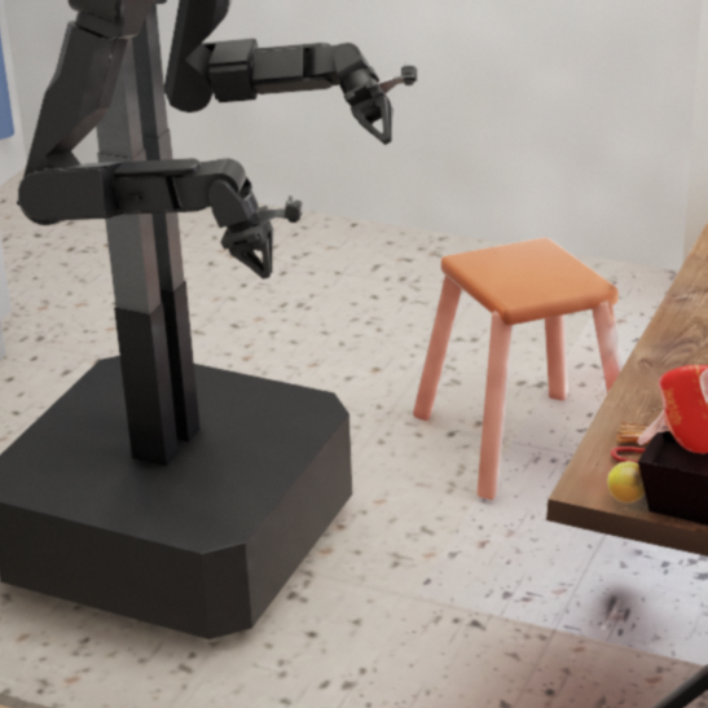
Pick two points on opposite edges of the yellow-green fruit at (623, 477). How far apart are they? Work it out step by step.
Physical size ≈ 6.0 cm
Opposite edges: (620, 463), (629, 503)
Apparent size = sqrt((629 - 620)^2 + (503 - 463)^2) = 41 px
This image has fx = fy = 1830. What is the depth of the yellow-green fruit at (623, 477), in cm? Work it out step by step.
Depth = focal length * physical size / apparent size = 1830 * 6.0 / 41 = 267.8 cm
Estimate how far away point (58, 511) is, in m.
3.560
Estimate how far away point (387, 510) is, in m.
3.929
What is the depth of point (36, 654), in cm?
358.7
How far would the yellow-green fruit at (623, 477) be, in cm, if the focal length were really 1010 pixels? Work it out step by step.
Depth = focal length * physical size / apparent size = 1010 * 6.0 / 41 = 147.8 cm
